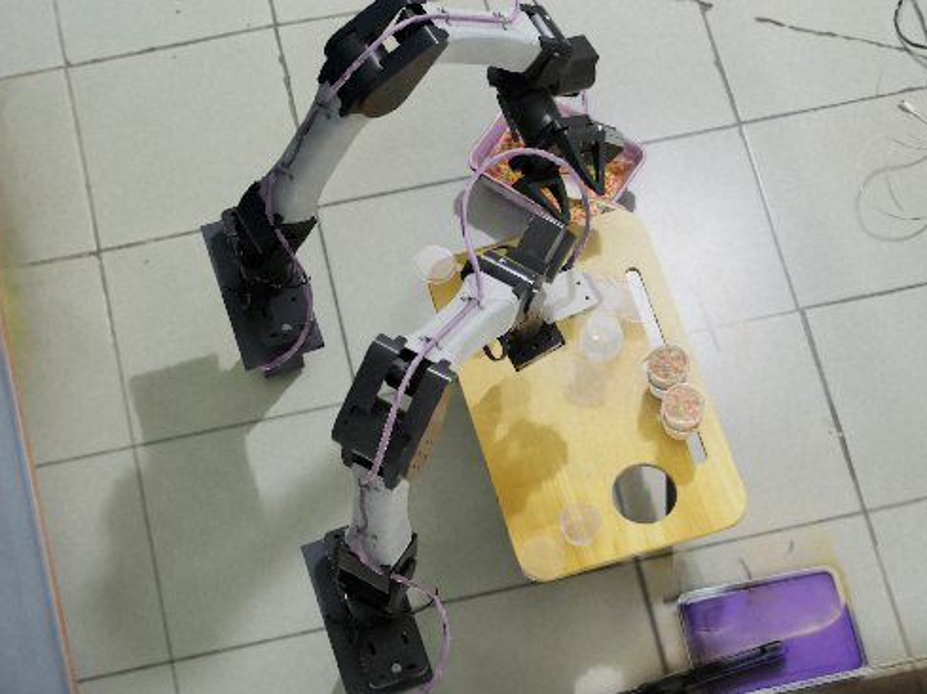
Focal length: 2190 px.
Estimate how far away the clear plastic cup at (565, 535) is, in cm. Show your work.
True size ≈ 12.0 cm
Edge pixels: (523, 576), (595, 508)
Size in the image = √((595 − 523)² + (576 − 508)²) = 99 px
Depth = focal length × true size / size in the image = 2190 × 12.0 / 99 = 265.5 cm
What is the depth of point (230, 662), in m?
2.774
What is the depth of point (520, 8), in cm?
257.8
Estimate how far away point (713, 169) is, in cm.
307.4
